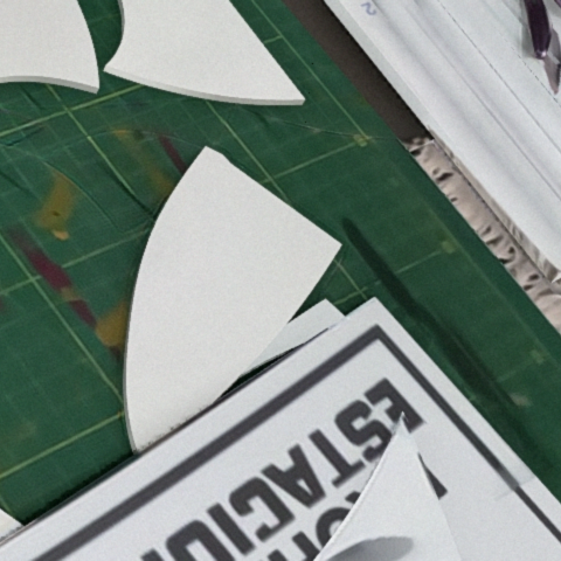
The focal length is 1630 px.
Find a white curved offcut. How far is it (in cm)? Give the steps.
Pixel: (234, 247)
Opposite edges: (136, 273), (253, 361)
Size in the image = √((253 - 136)² + (361 - 273)²) = 146 px
Actual size ≈ 4.5 cm
Depth = focal length · actual size / size in the image = 1630 · 4.5 / 146 = 50.2 cm
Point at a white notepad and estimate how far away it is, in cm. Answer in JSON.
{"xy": [427, 48], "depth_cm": 60.0}
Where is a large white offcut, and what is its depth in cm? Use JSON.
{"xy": [158, 50], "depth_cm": 55.8}
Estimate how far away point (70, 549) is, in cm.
43.3
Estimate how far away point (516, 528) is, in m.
0.509
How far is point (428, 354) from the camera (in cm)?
53.7
